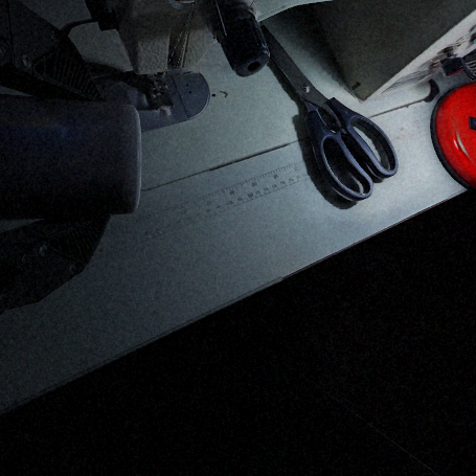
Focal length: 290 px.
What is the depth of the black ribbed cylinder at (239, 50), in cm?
15.2
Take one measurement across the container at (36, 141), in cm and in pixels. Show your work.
True size ≈ 6.0 cm
Endpoints: (36, 97), (36, 218)
Size in the image = 218 - 97 = 121 px
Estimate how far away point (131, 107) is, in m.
0.16
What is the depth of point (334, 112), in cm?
31.7
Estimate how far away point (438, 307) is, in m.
1.20
